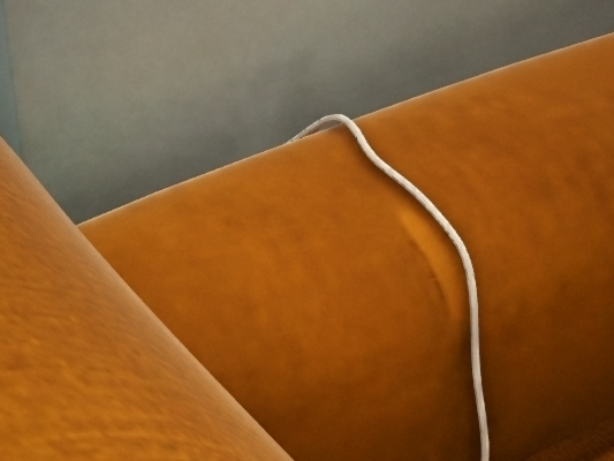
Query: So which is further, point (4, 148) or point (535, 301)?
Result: It would be point (535, 301).
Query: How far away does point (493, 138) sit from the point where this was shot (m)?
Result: 1.39 m from the camera.
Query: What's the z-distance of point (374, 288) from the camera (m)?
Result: Estimated at 1.31 m.
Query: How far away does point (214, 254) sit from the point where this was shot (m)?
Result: Point (214, 254) sits about 1.31 m away.
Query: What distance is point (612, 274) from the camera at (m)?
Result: 1.38 m or so.
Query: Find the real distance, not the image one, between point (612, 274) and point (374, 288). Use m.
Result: It's about 0.15 m.
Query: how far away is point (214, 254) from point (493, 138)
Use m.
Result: 0.19 m
